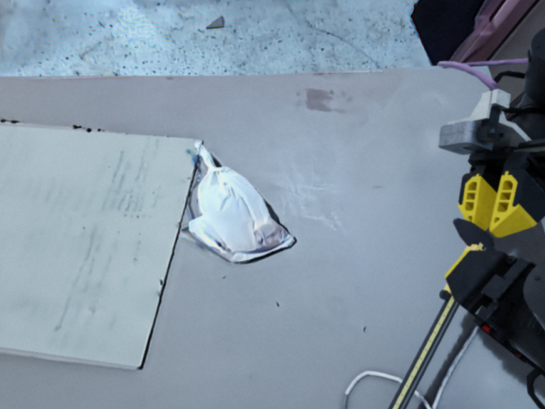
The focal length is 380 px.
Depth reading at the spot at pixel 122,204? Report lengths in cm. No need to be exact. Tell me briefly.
56 cm.
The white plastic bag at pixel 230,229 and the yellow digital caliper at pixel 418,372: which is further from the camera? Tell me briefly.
The white plastic bag is further away.
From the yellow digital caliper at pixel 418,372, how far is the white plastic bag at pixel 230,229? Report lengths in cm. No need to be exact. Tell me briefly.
That's roughly 28 cm.
